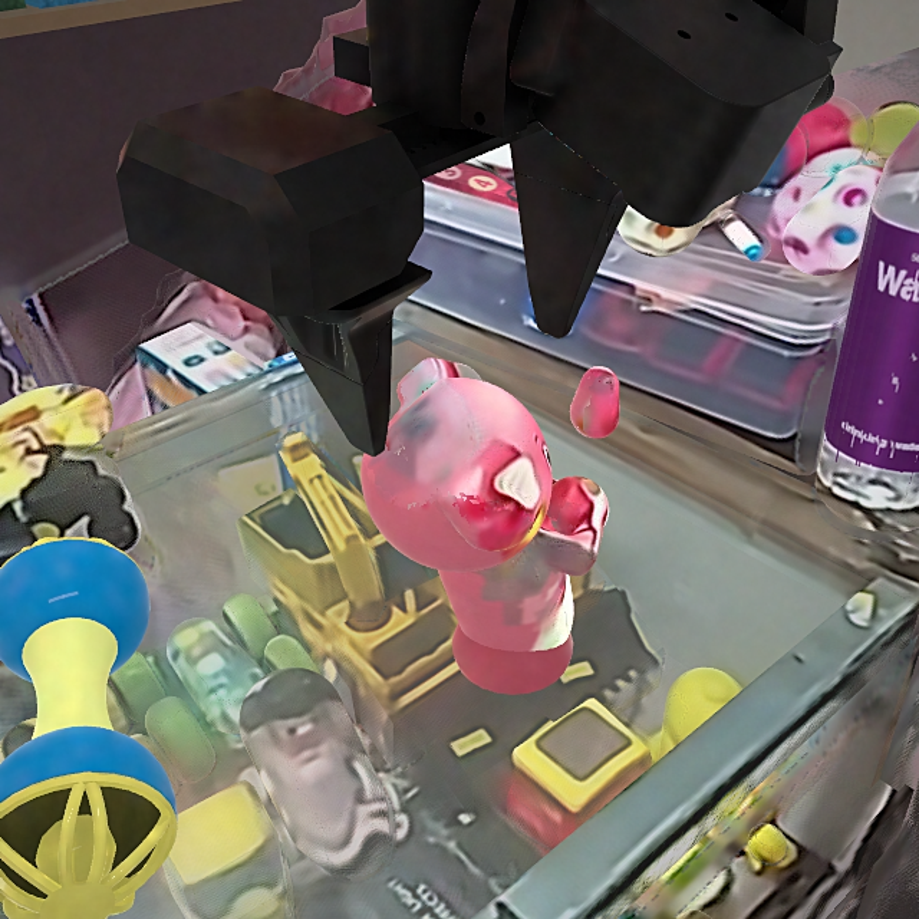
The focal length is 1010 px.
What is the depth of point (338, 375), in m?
0.266
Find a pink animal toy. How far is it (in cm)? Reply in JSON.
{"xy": [437, 473], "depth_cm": 34.6}
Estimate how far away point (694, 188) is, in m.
0.212
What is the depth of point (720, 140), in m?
0.203
